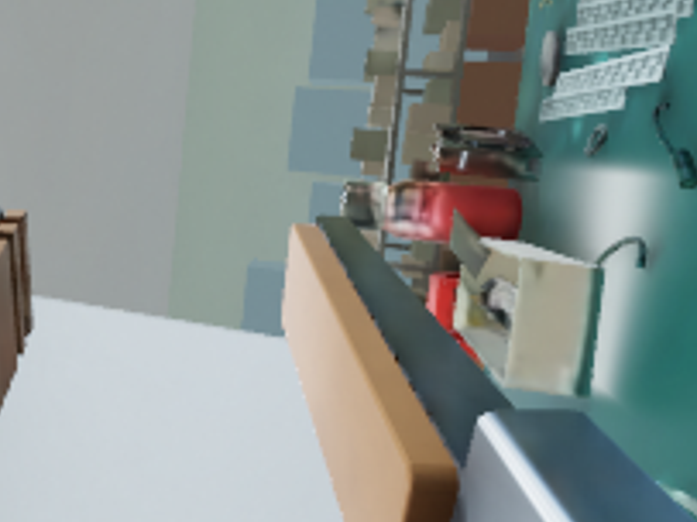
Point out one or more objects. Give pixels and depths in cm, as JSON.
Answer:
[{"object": "open carton", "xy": [544, 327], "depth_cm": 64.4}]

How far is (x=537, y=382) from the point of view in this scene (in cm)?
65.0

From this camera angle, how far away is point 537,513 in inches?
1.31

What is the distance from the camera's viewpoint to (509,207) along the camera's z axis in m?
0.90

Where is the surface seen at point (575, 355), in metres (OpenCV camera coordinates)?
(0.195, 0.082, 0.648)

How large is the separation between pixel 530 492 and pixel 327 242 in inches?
1.49

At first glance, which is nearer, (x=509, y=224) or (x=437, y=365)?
(x=437, y=365)

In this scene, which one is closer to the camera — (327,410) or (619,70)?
(327,410)

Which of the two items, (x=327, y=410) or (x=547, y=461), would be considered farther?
(x=327, y=410)

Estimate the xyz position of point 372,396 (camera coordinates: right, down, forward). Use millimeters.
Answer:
(1, 9, 46)

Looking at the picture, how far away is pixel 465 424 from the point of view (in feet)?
0.14

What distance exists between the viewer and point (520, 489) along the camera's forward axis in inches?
1.35

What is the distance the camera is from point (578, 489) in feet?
0.11

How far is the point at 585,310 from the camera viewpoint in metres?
0.64

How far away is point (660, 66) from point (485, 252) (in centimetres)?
31.6

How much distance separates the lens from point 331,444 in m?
0.06

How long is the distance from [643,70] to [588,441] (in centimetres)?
61.5
